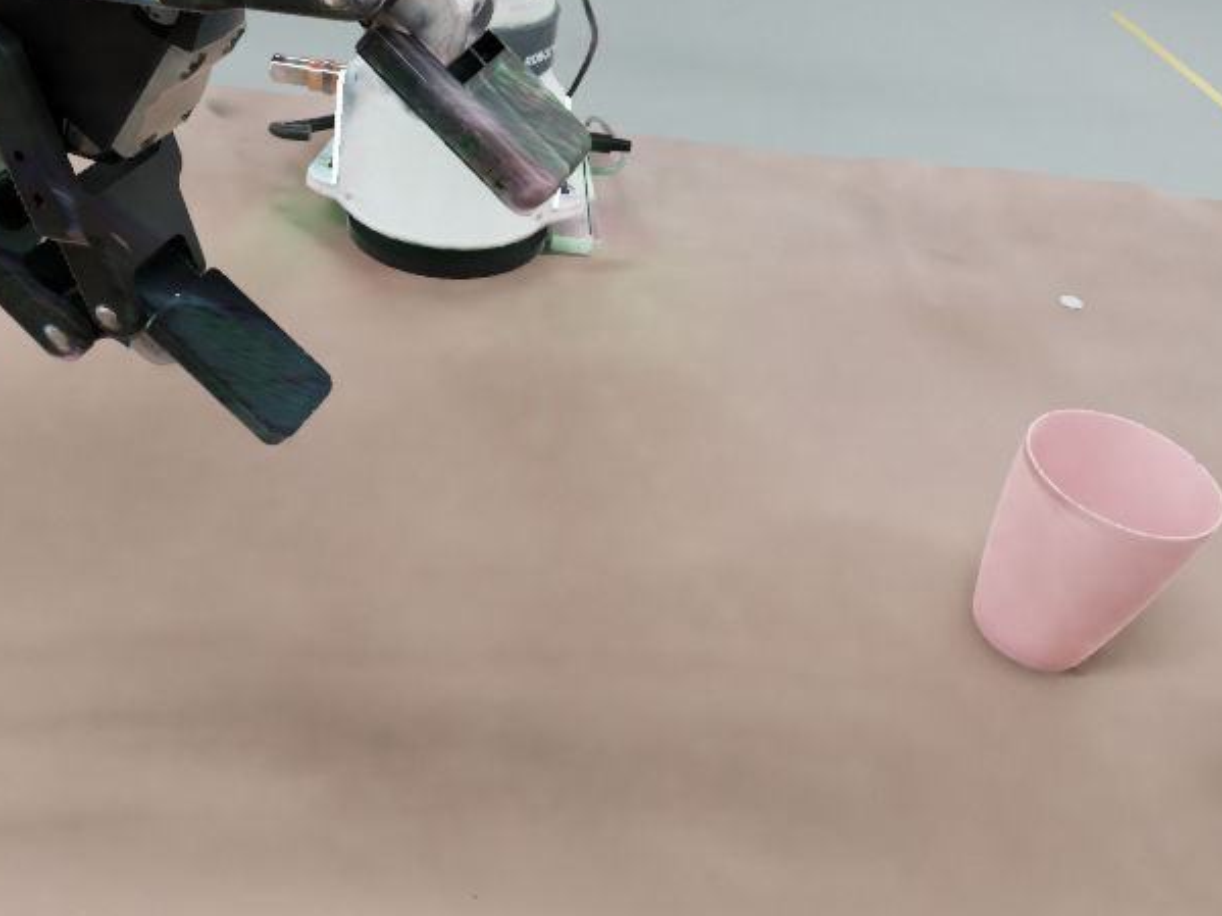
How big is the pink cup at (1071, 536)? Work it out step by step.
Real span ≈ 12.1 cm
Endpoints: (983, 634), (1162, 435)
Span in the image = √((1162 - 983)² + (634 - 435)²) = 268 px
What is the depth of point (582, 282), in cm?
72.8
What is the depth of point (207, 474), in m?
0.544
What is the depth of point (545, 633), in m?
0.490
